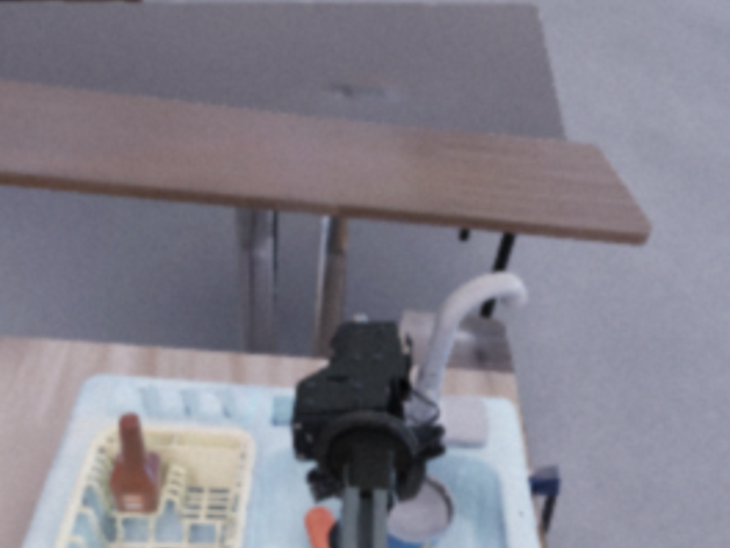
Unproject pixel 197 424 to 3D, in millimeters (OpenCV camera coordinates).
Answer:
(-141, 138, 669)

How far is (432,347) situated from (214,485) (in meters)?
0.224

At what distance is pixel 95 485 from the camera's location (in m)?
0.612

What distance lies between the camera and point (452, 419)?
0.685 m

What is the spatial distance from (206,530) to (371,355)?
1.082ft

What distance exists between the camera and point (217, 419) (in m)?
0.668

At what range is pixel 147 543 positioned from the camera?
628 mm

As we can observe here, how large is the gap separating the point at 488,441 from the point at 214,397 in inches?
9.64

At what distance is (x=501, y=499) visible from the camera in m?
0.638

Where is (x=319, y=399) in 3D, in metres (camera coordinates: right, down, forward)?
(-0.022, 0.068, 0.383)

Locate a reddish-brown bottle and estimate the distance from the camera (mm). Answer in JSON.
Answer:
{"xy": [134, 460], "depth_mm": 593}

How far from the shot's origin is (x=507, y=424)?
0.699 metres

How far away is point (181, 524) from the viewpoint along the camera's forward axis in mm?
654

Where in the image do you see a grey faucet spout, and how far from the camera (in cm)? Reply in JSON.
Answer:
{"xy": [510, 283], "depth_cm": 61.1}

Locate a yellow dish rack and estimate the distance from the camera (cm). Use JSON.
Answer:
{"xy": [206, 469], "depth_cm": 65.0}

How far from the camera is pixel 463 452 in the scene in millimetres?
672
